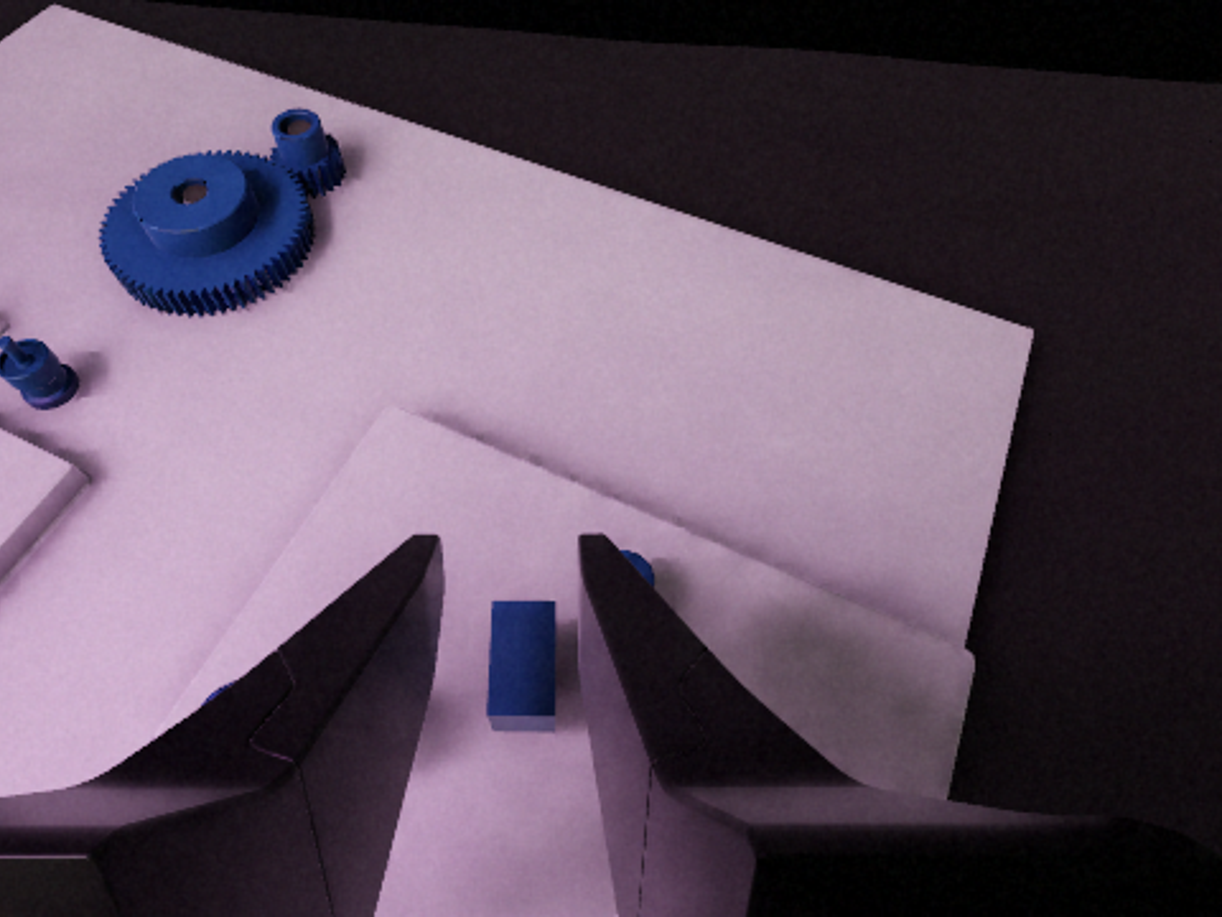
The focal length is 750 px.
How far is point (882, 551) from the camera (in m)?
0.188
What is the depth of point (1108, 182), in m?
0.263
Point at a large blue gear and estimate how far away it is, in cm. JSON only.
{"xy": [197, 268], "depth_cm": 22.1}
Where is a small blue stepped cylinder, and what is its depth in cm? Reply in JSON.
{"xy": [29, 360], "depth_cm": 20.0}
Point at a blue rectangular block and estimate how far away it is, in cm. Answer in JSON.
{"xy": [520, 689], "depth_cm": 13.3}
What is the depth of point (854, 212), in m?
0.256
